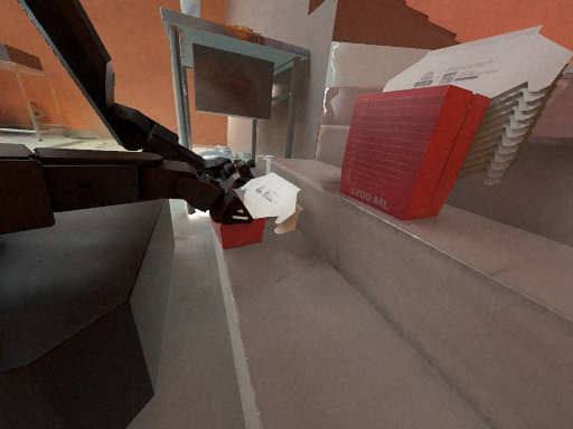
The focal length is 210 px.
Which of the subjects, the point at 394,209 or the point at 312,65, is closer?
the point at 394,209

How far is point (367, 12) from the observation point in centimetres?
84.0

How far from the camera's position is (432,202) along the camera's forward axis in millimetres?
369

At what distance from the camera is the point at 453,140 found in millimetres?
320

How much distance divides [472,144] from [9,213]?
2.094 feet

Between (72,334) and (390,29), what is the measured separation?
1.349 meters

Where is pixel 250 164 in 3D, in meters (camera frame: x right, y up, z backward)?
(-0.147, 0.202, -0.831)

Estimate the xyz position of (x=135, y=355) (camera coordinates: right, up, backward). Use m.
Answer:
(-0.211, -0.199, -0.288)

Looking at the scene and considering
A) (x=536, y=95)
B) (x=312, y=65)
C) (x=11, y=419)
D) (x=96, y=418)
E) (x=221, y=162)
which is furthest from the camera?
(x=312, y=65)

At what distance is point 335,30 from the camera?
2.689ft

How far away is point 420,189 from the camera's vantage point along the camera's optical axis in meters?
0.335

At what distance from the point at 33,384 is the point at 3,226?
164mm

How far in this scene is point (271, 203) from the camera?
581 mm

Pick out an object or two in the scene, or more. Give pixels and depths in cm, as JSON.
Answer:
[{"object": "stacked cardboard food boxes", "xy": [369, 124], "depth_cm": 39.1}]

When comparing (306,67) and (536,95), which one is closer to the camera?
(536,95)

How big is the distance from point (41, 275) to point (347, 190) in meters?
0.529

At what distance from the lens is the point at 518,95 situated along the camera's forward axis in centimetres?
30.6

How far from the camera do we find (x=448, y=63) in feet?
1.315
